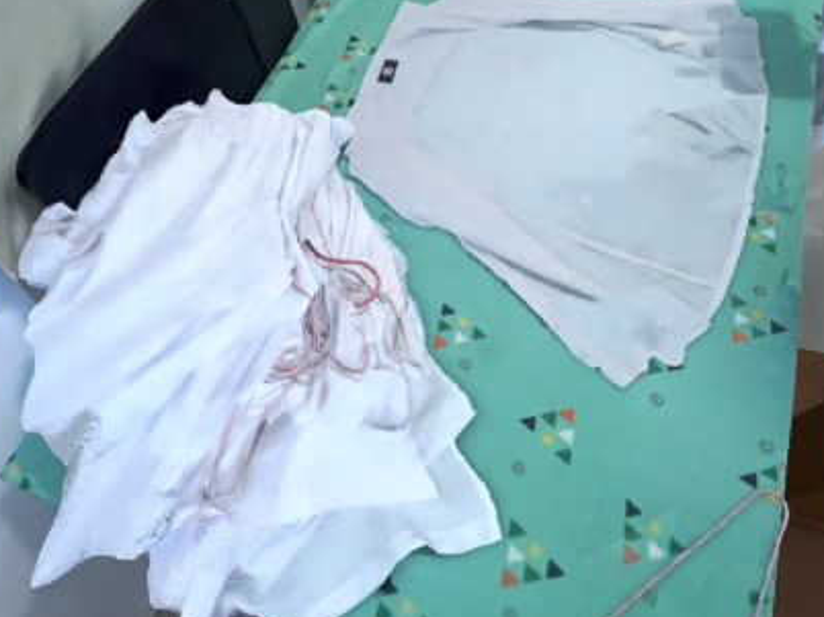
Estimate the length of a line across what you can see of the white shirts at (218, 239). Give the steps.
Real span: about 42.4 cm
Edges: (79, 444), (307, 110)
Span in pixels = sqrt((307 - 79)^2 + (444 - 110)^2) = 404 px
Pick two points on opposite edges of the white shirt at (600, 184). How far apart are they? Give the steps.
Real span: about 53.3 cm
Edges: (348, 169), (753, 194)
Span in pixels = sqrt((753 - 348)^2 + (194 - 169)^2) = 406 px
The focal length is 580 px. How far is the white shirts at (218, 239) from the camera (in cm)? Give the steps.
Depth = focal length * real span / span in pixels = 580 * 42.4 / 404 = 60.9 cm
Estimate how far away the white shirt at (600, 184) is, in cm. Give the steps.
Depth = focal length * real span / span in pixels = 580 * 53.3 / 406 = 76.1 cm
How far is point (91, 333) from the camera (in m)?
0.574
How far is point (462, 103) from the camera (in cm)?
87.1
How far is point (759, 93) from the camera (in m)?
0.829
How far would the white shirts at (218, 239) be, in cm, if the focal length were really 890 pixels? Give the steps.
Depth = focal length * real span / span in pixels = 890 * 42.4 / 404 = 93.4 cm
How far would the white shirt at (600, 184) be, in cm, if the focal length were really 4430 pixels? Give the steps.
Depth = focal length * real span / span in pixels = 4430 * 53.3 / 406 = 581.6 cm
